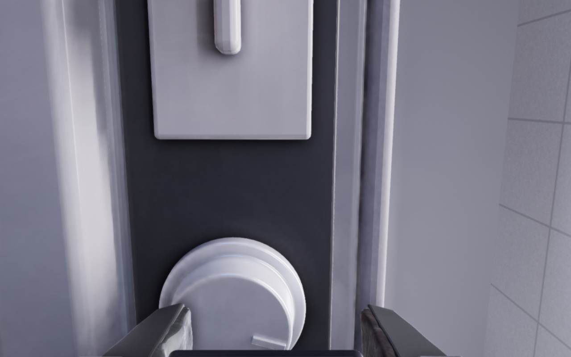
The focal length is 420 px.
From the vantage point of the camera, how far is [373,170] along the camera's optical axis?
14.2cm

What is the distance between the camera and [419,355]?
0.10 m

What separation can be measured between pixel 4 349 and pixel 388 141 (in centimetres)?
14.0

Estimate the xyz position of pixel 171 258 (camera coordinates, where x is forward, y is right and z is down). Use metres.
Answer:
(0.144, -0.039, 0.028)

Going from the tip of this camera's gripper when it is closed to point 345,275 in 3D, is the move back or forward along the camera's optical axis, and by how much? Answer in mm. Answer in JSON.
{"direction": "forward", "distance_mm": 23}

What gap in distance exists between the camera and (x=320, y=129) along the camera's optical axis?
5.45 inches

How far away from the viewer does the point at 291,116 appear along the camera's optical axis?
0.13 m

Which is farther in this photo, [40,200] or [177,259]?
[177,259]

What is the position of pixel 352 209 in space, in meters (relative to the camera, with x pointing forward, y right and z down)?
(0.147, 0.023, 0.011)

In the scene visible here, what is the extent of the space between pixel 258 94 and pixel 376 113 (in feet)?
0.13

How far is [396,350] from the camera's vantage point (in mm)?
97

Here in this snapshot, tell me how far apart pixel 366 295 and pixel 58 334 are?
0.336 ft

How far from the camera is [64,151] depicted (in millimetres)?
122

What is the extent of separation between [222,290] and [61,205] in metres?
0.05

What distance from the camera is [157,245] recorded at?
143 mm

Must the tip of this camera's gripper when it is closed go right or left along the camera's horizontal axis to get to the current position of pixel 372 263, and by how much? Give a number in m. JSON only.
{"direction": "right", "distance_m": 0.034}

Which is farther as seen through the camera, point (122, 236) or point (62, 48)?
point (122, 236)

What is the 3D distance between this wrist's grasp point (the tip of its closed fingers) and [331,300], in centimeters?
3.0

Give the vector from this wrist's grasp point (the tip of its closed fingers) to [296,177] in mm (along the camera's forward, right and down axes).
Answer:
(13, 7, -48)

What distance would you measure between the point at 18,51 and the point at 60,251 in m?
0.06

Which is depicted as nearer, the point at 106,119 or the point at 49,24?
the point at 49,24

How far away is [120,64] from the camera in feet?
0.43

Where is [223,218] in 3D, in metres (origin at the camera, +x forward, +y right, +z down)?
(0.142, -0.021, 0.014)

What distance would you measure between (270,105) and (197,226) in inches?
1.89

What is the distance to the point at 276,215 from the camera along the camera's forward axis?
5.64 inches
